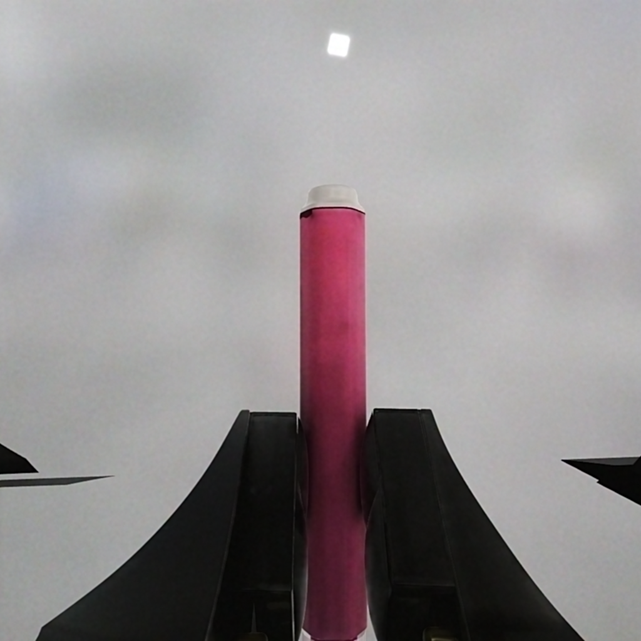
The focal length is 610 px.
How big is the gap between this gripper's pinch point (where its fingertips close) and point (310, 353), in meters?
0.02

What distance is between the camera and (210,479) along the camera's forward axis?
104 mm

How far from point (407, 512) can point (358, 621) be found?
0.123ft

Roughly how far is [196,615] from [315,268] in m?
0.07

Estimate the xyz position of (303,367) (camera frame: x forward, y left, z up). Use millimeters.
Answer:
(132, 4, -10)

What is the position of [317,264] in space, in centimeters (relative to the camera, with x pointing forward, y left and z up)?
(12.9, 0.1, 1.2)

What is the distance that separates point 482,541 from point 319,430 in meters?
0.04

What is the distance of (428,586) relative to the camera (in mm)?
93

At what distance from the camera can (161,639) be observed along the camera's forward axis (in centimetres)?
6.9

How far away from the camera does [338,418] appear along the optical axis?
0.417 feet

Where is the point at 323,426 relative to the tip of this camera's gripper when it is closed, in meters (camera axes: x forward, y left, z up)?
(-0.008, 0.002, 0.006)

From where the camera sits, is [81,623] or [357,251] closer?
[81,623]

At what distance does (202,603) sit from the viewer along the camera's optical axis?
76 millimetres

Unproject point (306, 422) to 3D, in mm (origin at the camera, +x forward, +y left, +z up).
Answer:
(130, 3, -22)

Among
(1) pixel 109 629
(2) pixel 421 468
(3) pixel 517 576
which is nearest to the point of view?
(1) pixel 109 629

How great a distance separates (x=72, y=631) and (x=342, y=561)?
0.07 metres

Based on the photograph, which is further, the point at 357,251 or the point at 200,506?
the point at 357,251

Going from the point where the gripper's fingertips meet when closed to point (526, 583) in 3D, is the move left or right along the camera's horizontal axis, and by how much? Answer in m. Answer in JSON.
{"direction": "right", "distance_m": 0.028}

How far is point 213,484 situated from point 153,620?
32 millimetres

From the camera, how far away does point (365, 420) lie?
0.13 m

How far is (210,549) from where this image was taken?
87mm

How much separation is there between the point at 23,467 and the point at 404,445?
4.28 inches

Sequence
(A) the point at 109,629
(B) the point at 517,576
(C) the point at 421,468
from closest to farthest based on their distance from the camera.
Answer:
(A) the point at 109,629 < (B) the point at 517,576 < (C) the point at 421,468

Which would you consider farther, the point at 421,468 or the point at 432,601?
the point at 421,468

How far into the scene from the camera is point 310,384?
129mm

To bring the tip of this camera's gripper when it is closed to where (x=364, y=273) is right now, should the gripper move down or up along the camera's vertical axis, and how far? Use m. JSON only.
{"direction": "up", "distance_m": 0.038}

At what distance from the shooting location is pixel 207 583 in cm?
8.0
